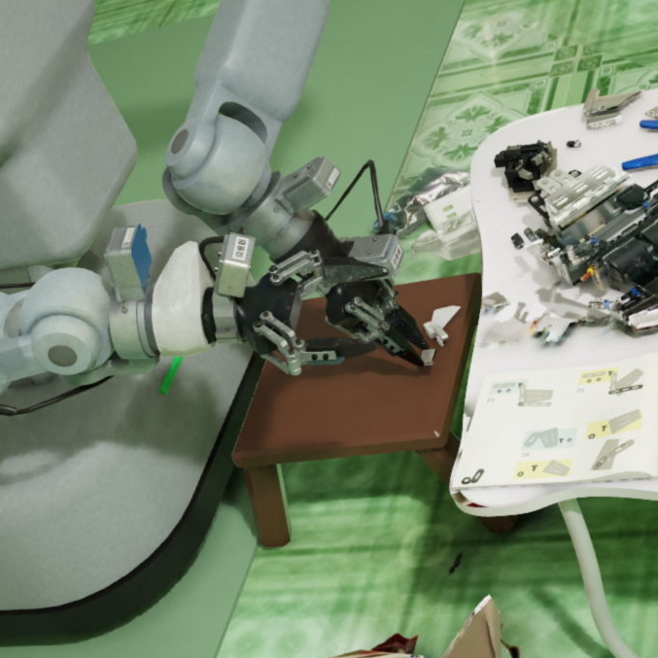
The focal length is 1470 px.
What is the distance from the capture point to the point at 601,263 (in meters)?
1.37

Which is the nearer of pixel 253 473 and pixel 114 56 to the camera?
pixel 253 473

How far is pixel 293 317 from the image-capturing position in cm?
131.8

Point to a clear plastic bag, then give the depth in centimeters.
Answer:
[456, 246], 199.3 centimeters

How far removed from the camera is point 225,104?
1.47m

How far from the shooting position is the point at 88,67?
5.178ft

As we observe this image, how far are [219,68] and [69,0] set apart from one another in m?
0.20

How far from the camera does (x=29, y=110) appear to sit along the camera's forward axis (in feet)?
4.76

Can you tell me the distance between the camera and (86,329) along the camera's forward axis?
133.1 cm

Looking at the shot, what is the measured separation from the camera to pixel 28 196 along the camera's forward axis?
149.2 cm

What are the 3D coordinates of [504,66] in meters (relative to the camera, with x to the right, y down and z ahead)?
(0.280, -0.418, 2.352)

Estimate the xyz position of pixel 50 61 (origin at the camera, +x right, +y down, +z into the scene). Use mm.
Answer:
(-281, -269, 1485)

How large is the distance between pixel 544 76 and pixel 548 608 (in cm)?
104.3

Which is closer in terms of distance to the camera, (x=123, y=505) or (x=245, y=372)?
(x=123, y=505)

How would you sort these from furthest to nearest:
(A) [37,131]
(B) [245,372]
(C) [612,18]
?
1. (C) [612,18]
2. (B) [245,372]
3. (A) [37,131]

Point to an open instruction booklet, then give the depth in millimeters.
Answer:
(608, 414), 1271 millimeters

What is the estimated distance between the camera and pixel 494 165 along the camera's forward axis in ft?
5.41

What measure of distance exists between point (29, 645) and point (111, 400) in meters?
0.34

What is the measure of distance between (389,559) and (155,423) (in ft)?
1.00

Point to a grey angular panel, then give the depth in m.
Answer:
(605,104), 1.625 m
